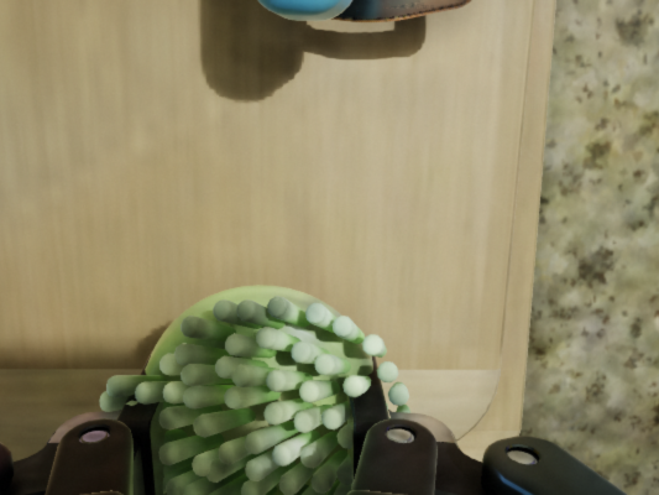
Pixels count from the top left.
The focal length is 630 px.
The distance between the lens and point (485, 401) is 208 mm.
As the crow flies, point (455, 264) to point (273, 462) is 98 mm.
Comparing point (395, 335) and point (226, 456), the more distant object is point (395, 335).
